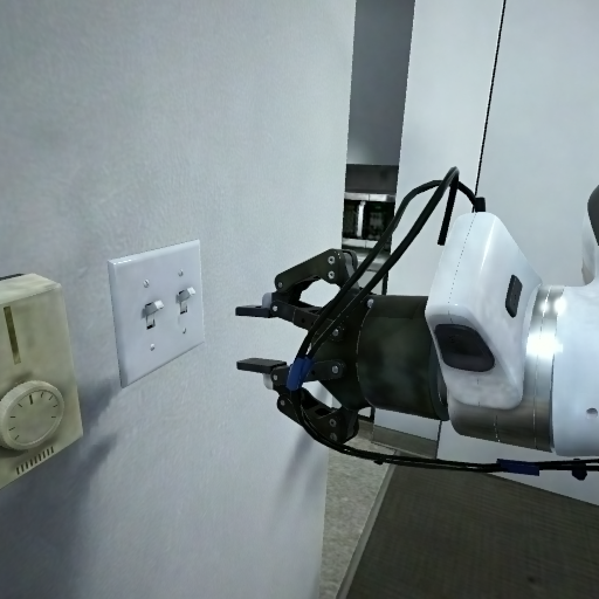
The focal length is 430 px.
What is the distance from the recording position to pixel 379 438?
218.5cm

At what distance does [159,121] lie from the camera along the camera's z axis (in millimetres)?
371

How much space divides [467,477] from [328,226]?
5.538 ft

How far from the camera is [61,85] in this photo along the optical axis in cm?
28.7

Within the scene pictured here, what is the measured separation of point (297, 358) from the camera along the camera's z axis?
0.793 feet

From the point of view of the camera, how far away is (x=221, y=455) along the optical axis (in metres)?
0.555

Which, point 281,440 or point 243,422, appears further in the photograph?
point 281,440

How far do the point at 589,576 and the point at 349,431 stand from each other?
178.6 centimetres

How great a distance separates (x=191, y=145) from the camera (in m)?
0.412

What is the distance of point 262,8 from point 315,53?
0.152 m

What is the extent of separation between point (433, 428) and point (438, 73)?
1525 millimetres

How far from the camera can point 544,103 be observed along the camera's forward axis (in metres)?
1.537

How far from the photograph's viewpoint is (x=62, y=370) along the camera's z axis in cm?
27.3

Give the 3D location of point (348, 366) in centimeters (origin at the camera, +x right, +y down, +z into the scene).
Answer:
(3.3, 4.5, 29.3)

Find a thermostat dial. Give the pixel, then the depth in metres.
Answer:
(23,431), 0.248 metres

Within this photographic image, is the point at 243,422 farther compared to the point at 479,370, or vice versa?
the point at 243,422

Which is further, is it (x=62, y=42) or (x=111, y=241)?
(x=111, y=241)

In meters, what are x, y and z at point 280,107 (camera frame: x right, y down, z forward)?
(-0.025, -0.245, 0.553)

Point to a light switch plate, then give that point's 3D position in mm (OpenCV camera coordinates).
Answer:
[142, 288], at (-136, -10, 376)
